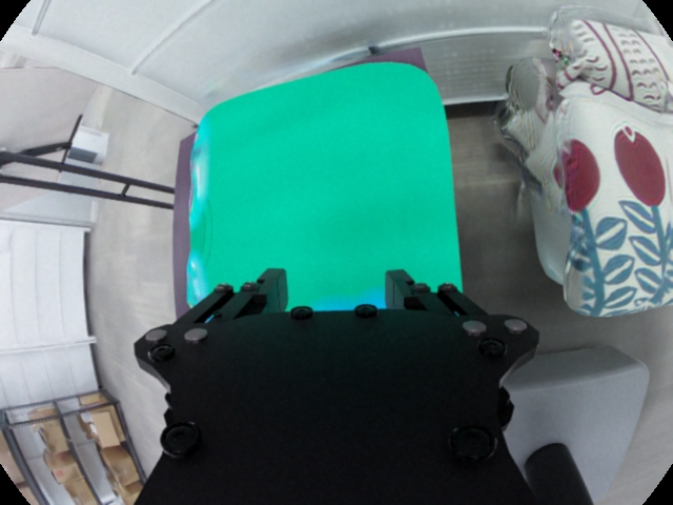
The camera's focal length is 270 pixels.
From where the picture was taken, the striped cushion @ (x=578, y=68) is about 0.261 metres away.
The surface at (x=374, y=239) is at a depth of 0.231 metres.
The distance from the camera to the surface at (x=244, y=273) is 0.287 metres.
